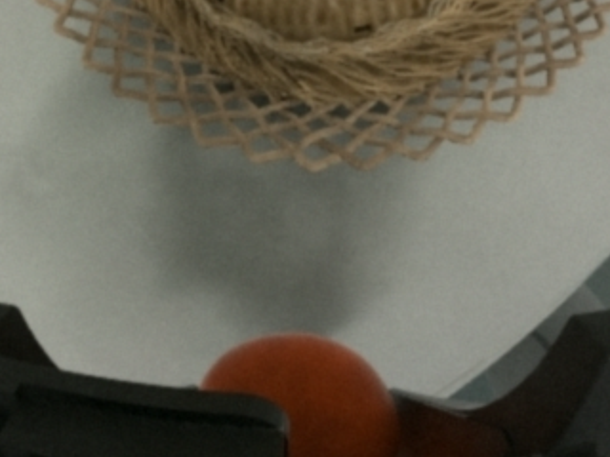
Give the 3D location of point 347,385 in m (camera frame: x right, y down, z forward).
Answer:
(0.012, 0.043, 0.110)

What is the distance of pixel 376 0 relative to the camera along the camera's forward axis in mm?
149

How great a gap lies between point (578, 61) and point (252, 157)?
10.7 cm

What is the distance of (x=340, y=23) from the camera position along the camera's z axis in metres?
0.154

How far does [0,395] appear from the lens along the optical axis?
0.120 feet

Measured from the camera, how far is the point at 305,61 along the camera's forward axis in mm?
156

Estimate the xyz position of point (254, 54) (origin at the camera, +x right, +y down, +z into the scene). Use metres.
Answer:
(-0.020, -0.069, 0.157)

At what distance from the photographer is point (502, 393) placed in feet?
1.453

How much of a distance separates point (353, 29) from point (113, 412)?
0.157 meters

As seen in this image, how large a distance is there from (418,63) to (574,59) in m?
0.062

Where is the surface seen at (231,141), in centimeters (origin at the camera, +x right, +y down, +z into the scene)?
(-2.3, -2.7, 12.7)

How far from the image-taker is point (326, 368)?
0.112 meters

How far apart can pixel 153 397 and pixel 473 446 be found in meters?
0.071

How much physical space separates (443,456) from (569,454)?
6.5 cm

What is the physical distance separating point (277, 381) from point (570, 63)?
0.420ft

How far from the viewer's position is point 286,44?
0.495 ft

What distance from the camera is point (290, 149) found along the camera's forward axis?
128mm

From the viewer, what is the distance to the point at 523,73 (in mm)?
123

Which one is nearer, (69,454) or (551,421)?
(69,454)
